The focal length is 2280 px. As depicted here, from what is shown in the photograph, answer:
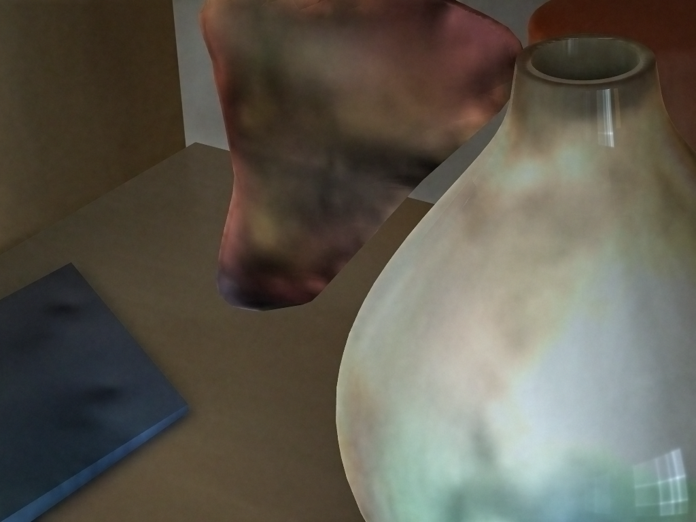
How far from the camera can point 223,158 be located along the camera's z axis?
74.8 centimetres

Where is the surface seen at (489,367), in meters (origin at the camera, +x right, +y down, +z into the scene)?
(0.029, 0.022, 0.462)

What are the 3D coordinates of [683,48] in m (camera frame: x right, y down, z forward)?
(0.083, -0.052, 0.562)

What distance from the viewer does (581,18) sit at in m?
0.584

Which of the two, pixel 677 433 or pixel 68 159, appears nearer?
pixel 677 433

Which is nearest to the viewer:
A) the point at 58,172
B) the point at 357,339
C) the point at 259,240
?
the point at 357,339

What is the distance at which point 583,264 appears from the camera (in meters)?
0.460

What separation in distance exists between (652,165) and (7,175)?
0.911 ft

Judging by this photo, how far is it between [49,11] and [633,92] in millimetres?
273

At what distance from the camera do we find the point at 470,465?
0.463 metres

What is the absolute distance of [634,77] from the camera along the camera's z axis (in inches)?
18.16

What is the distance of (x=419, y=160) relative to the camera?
0.499 m

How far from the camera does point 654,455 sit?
455 mm

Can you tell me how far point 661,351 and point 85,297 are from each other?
247mm

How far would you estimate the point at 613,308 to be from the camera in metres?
0.457

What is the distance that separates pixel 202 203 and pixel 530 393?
278mm

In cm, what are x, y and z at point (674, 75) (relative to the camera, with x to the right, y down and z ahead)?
(8.0, -4.6, 56.2)

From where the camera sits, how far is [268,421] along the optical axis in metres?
0.600

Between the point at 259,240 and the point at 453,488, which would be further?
the point at 259,240

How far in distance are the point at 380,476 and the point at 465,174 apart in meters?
0.067

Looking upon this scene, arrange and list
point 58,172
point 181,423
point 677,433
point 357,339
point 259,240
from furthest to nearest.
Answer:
1. point 58,172
2. point 181,423
3. point 259,240
4. point 357,339
5. point 677,433

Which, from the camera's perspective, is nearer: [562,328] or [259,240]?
[562,328]

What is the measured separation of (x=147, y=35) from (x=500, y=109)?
0.877ft
